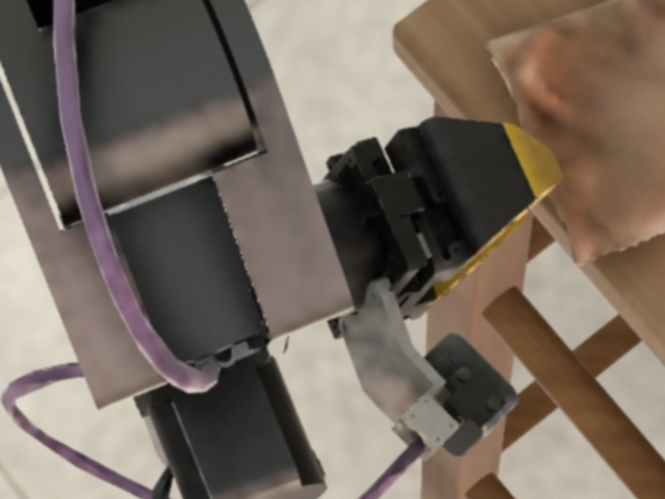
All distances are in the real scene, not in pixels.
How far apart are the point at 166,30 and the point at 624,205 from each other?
0.459m

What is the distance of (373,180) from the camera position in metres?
1.393

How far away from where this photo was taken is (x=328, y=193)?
1416 mm

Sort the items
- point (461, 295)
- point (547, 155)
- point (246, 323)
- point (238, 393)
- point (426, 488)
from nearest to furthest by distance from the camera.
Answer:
1. point (246, 323)
2. point (238, 393)
3. point (547, 155)
4. point (461, 295)
5. point (426, 488)

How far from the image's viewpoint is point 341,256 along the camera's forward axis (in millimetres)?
1404

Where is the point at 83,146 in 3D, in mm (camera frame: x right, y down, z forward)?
(-75, -31, 1021)

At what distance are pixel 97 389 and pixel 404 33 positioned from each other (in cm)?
48.5

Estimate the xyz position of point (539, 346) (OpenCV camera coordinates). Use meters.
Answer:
(0.115, 0.054, 1.869)

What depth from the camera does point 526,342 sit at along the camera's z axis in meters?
1.871

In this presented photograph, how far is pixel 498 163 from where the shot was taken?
55.83 inches

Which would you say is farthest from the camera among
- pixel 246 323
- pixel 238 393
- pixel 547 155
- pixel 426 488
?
pixel 426 488

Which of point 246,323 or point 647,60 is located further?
point 647,60

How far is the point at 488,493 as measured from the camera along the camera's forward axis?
2335mm

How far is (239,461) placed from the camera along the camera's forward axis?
1341mm

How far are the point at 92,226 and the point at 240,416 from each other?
0.336 m

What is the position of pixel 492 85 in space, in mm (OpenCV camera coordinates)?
(73, -75, 1534)

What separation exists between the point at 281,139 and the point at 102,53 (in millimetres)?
63

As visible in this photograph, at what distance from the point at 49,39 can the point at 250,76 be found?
0.065 m

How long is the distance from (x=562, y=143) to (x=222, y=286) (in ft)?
1.303

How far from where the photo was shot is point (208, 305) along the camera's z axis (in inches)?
44.10

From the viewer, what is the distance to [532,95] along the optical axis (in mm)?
1492

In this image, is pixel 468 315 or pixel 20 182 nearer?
pixel 20 182

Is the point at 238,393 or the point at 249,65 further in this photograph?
the point at 238,393
